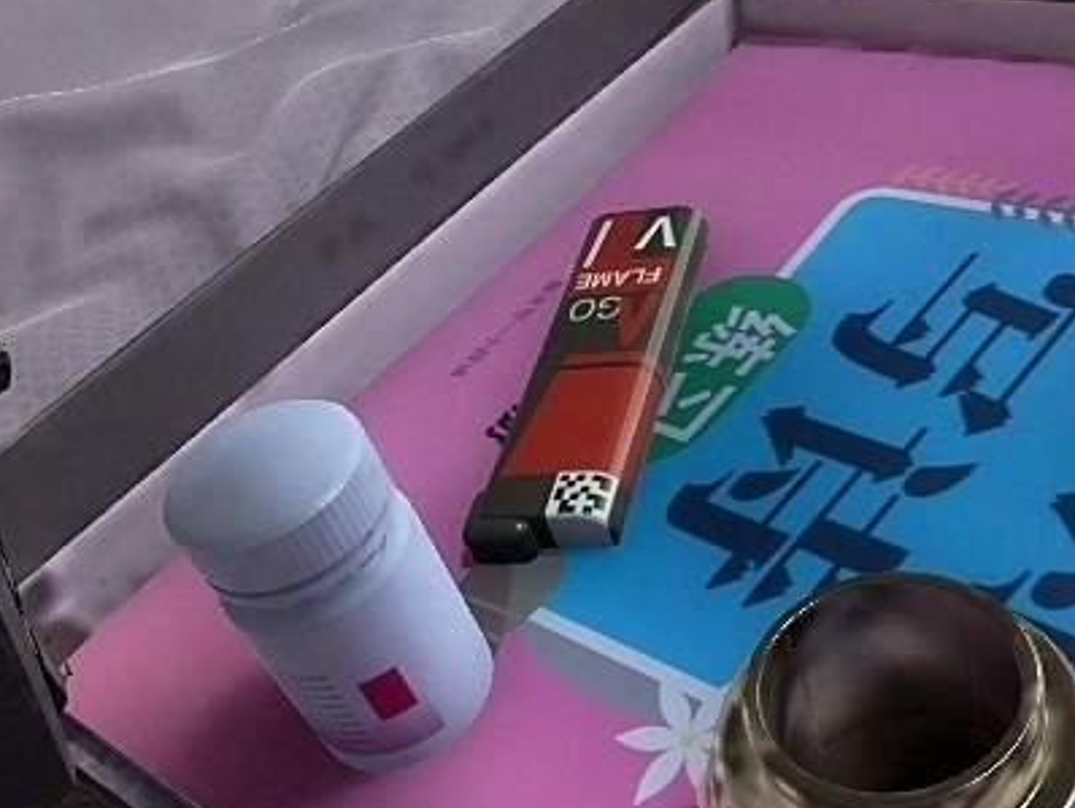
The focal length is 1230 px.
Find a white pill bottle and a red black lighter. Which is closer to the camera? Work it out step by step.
White pill bottle: pixel (360, 660), depth ≈ 15.2 cm
Red black lighter: pixel (541, 471), depth ≈ 18.9 cm
Depths: 15.2 < 18.9
Closer to the camera: white pill bottle
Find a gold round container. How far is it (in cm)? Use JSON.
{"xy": [944, 725], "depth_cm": 13.9}
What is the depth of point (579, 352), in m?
0.207
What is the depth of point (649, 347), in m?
0.204
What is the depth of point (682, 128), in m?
0.270
